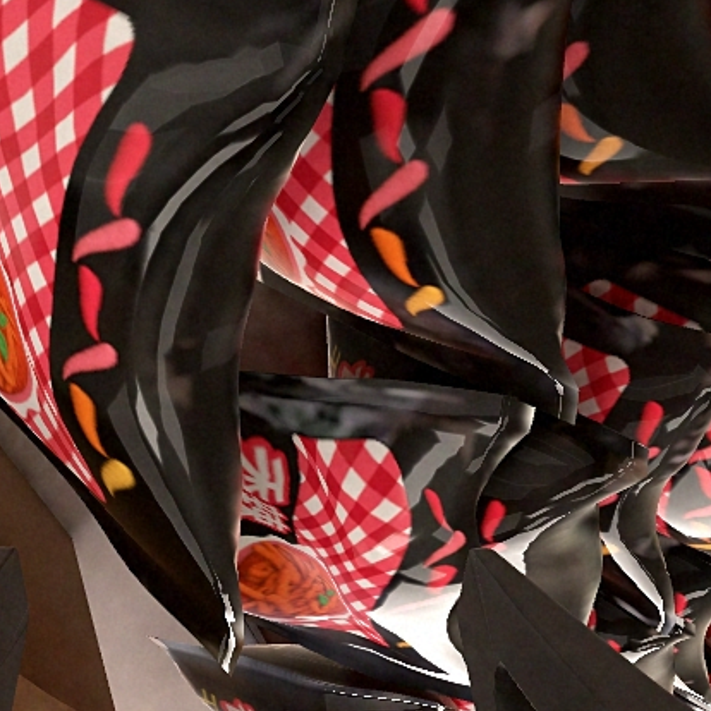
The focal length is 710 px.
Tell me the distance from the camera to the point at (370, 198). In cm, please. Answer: Its depth is about 14.7 cm.
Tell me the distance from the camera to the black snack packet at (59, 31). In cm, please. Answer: Its depth is about 12.8 cm.
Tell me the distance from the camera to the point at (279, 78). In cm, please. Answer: Its depth is about 11.4 cm.
